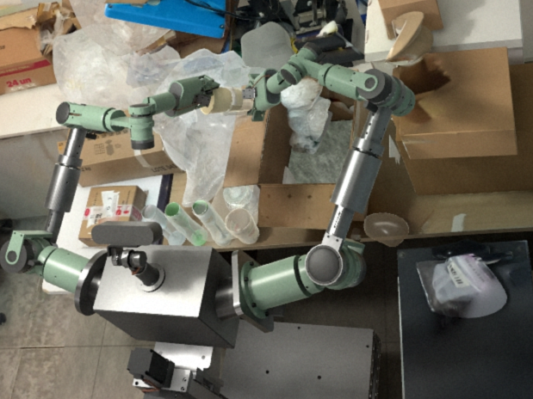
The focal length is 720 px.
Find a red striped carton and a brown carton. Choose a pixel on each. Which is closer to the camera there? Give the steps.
Red striped carton: pixel (3, 46), depth ≈ 297.2 cm
Brown carton: pixel (455, 81), depth ≈ 181.5 cm
Depths: 181.5 < 297.2
Answer: brown carton
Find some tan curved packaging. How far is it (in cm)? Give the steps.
Location: (410, 31)
Opposite edges: (406, 64), (416, 11)
Apparent size = sqrt((416 - 406)^2 + (64 - 11)^2) = 54 px
Real size ≈ 14.1 cm
Distance = focal length * real size / apparent size = 720 * 14.1 / 54 = 188.0 cm
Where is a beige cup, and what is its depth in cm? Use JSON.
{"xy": [220, 101], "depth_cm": 197.7}
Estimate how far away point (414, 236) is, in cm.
210.4
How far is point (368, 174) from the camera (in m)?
1.475
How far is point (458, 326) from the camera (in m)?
1.760
